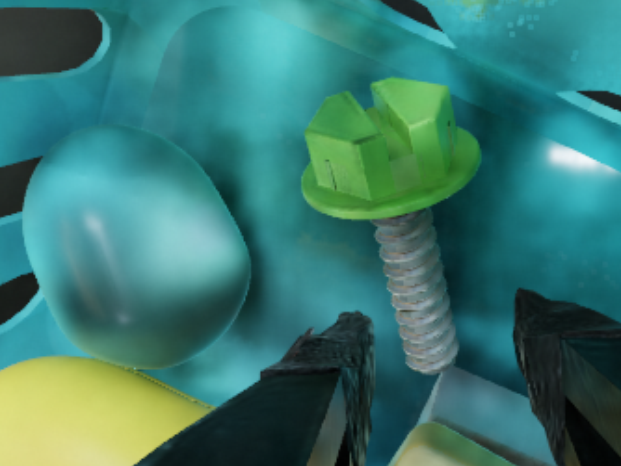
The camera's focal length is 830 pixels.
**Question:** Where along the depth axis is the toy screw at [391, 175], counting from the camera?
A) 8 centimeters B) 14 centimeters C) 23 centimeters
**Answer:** B) 14 centimeters

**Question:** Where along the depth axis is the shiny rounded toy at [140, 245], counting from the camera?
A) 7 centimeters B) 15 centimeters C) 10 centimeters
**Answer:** B) 15 centimeters

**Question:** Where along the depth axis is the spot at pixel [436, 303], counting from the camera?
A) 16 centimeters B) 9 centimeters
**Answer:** A) 16 centimeters

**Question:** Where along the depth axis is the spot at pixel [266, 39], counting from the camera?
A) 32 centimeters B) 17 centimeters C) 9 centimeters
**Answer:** B) 17 centimeters

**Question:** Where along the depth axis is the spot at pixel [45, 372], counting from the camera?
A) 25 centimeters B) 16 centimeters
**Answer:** B) 16 centimeters

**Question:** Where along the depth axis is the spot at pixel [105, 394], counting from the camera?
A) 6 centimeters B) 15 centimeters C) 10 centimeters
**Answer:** B) 15 centimeters

